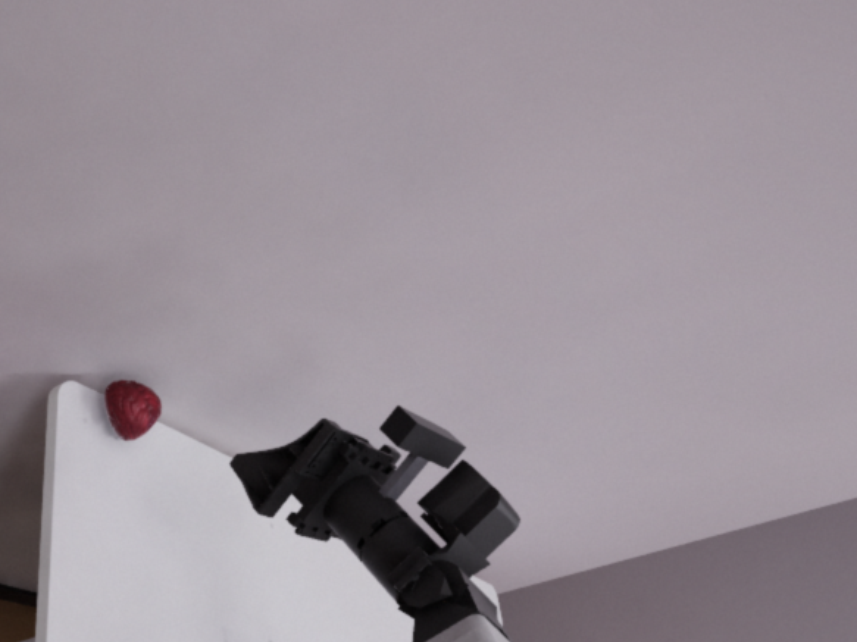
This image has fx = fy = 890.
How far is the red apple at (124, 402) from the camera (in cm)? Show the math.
True span ~ 7.0 cm
Edge pixels: (108, 386), (151, 428)
Apparent span = sqrt((151 - 108)**2 + (428 - 386)**2) = 60 px
Distance = focal length * true span / apparent span = 890 * 7.0 / 60 = 103.8 cm
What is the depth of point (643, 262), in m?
0.965
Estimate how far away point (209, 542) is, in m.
1.154
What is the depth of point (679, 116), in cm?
78.0
